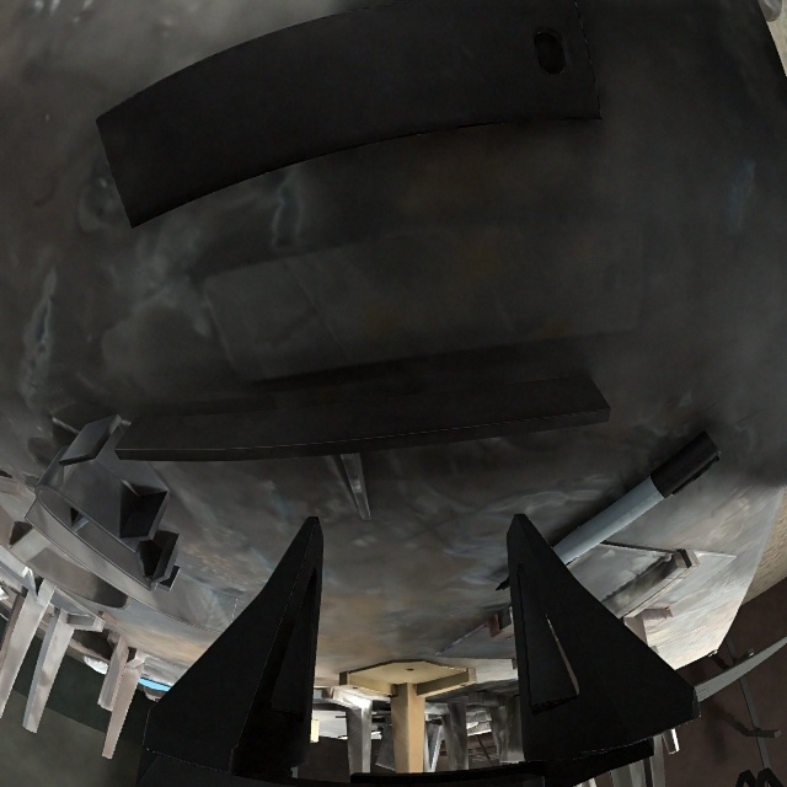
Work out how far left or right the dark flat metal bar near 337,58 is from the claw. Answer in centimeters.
Left 2.3 centimeters
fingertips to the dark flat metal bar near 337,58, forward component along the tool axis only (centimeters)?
5.4 centimeters
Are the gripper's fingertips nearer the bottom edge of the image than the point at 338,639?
No
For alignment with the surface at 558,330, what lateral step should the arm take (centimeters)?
Right 5.4 centimeters
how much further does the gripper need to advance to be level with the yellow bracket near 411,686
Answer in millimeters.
21 millimeters
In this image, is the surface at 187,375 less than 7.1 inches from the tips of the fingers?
Yes
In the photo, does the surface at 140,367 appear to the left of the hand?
Yes
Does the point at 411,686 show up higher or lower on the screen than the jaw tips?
Lower
